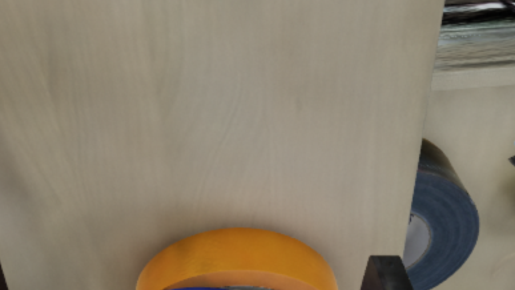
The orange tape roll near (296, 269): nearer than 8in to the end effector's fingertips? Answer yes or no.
yes
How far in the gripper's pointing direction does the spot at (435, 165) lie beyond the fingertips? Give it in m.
0.197m
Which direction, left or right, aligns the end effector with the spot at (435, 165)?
right
